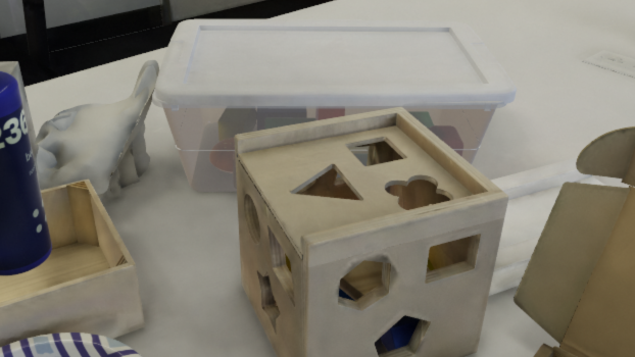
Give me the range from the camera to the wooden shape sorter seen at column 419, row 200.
50.6cm
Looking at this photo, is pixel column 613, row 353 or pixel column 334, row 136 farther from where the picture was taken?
Pixel column 334, row 136
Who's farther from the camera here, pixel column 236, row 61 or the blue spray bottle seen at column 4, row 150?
Pixel column 236, row 61
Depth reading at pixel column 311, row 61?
66.2cm
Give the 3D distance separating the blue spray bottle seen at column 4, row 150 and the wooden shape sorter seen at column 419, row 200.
29.5cm
